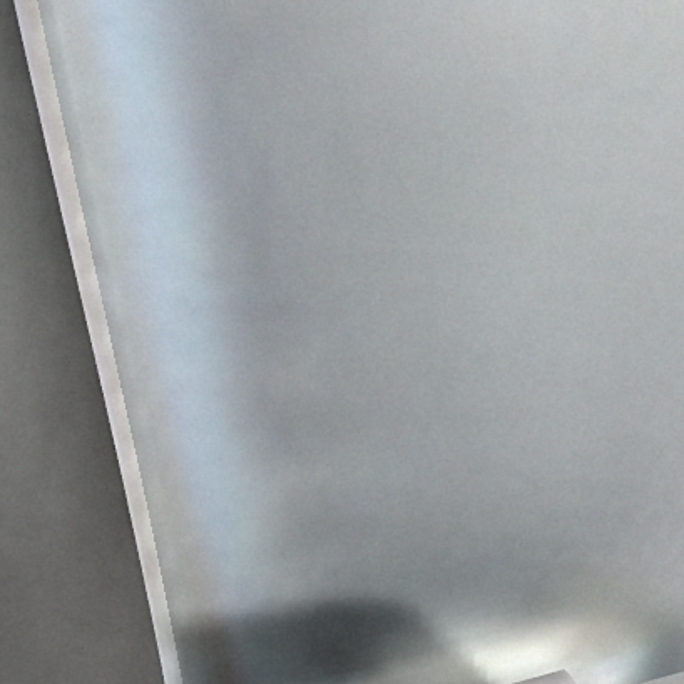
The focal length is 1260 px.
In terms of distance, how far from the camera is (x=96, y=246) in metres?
0.063

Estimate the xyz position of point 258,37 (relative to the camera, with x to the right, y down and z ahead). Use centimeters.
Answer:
(-0.4, -1.4, 5.9)

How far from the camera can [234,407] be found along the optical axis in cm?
7.0

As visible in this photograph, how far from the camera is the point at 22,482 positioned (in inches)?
4.50

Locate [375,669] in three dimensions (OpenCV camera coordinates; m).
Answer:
(0.002, 0.021, 0.083)

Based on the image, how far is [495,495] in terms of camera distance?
0.251 feet

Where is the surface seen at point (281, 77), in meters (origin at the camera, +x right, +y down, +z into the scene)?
(-0.003, -0.013, 0.060)

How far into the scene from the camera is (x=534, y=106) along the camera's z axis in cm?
6.2

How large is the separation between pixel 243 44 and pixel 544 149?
0.016 metres

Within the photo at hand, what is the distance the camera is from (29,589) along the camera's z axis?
0.121m

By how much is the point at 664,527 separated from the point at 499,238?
0.084 feet

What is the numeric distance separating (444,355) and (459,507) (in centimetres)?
1.1

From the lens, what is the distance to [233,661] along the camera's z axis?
0.081 meters

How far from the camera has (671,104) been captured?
0.208ft

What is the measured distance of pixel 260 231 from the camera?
0.210 ft
